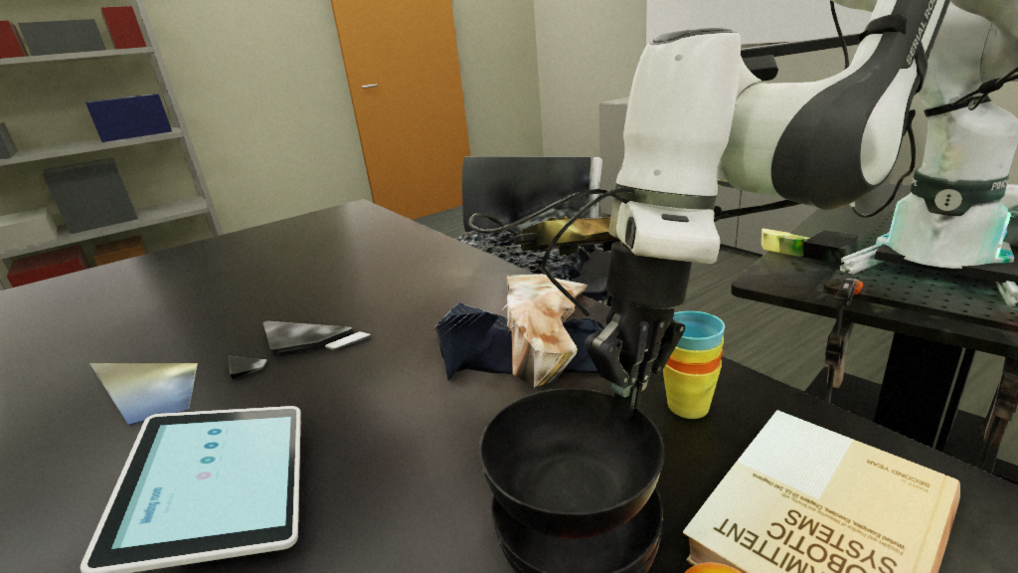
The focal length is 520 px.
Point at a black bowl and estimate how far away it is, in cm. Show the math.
Position in the image: (600, 484)
Opposite edges: (481, 463), (663, 463)
Apparent size = 663 - 481 = 182 px
Actual size ≈ 16.8 cm
Depth = focal length × actual size / apparent size = 520 × 16.8 / 182 = 48.0 cm
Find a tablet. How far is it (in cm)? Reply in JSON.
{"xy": [201, 510], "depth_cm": 59.0}
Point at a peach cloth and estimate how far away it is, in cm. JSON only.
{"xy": [535, 318], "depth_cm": 87.5}
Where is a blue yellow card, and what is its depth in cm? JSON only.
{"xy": [128, 393], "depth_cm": 92.5}
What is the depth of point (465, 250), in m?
1.416
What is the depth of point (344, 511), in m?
0.641
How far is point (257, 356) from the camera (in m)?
1.003
